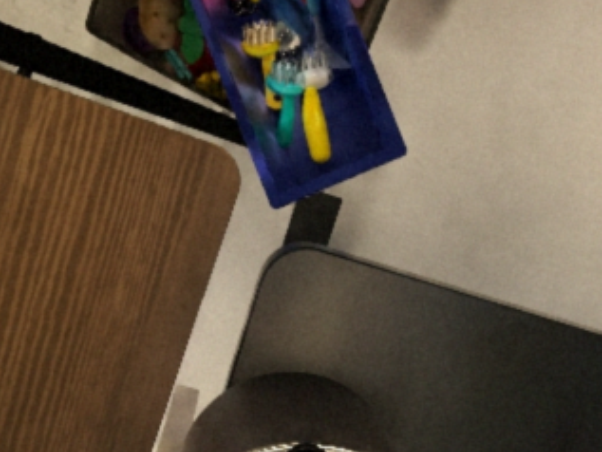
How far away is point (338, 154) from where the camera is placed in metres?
0.654

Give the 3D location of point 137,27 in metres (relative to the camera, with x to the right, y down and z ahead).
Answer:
(-0.199, -0.241, 0.746)

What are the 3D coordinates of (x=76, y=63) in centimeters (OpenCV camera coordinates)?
(-21.0, -15.1, 57.0)

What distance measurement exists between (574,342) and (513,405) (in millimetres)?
36

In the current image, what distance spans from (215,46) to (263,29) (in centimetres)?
9.0

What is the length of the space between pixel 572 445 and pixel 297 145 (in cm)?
46.4

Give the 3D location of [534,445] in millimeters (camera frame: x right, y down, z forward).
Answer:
(100, 94, 253)

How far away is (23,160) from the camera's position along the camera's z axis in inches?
9.93

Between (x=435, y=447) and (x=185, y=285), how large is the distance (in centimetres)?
12.8

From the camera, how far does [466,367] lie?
0.246 m

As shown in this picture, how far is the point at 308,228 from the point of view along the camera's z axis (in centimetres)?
93.5

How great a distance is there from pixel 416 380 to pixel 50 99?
0.190 metres

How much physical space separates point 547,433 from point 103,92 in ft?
1.687

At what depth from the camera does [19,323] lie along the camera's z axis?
0.261 meters

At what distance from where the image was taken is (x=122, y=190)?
0.257 meters

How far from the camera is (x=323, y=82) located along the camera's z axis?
64.0cm

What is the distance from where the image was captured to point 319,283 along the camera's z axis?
9.31 inches

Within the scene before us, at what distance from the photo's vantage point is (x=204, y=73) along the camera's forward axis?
0.741m
